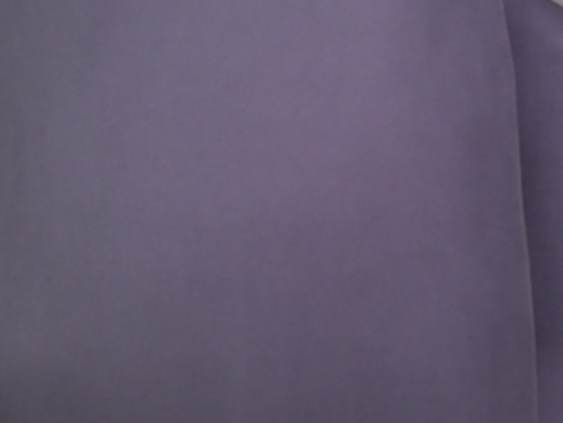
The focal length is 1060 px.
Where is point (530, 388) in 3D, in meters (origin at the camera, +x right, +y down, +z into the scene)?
(0.029, 0.021, 0.123)

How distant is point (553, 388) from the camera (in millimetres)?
154

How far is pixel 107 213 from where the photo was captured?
0.348ft

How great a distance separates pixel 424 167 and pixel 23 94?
42mm

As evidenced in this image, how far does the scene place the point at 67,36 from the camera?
0.108 meters

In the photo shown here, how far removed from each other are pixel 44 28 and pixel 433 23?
0.040 metres

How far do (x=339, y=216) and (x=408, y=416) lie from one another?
22mm

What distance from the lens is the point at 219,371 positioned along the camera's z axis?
10.7 cm

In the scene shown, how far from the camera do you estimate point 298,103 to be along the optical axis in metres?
0.104

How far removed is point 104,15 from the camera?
0.106 metres

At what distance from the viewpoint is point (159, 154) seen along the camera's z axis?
10.5 cm

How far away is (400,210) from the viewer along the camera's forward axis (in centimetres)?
10.8

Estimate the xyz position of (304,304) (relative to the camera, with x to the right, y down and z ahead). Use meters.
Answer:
(0.002, 0.009, 0.106)

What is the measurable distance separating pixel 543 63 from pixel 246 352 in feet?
0.196
